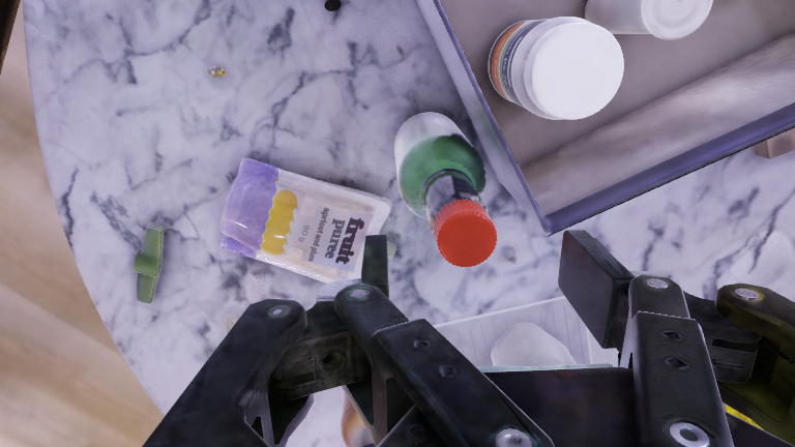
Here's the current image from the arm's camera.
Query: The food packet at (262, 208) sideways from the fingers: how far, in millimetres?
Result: 110 millimetres to the left
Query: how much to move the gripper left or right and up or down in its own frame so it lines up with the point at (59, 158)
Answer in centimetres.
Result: 25.6 centimetres to the left, then 1.3 centimetres down
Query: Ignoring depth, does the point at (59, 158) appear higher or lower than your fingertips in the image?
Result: higher
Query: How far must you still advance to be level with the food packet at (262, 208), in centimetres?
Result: 17.2 centimetres
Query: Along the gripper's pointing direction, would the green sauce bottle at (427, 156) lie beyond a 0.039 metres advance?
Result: yes
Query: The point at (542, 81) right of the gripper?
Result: yes
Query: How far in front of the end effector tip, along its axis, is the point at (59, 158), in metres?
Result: 0.202 metres
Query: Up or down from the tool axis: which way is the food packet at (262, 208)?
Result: down
